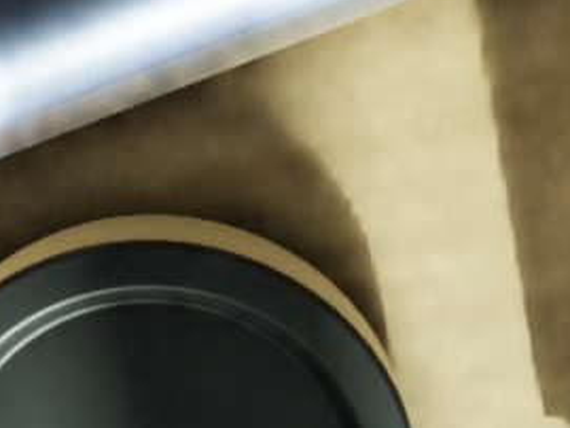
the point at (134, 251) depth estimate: 8.1 cm
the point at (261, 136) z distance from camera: 8.7 cm
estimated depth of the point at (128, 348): 8.4 cm
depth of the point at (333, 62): 8.6 cm
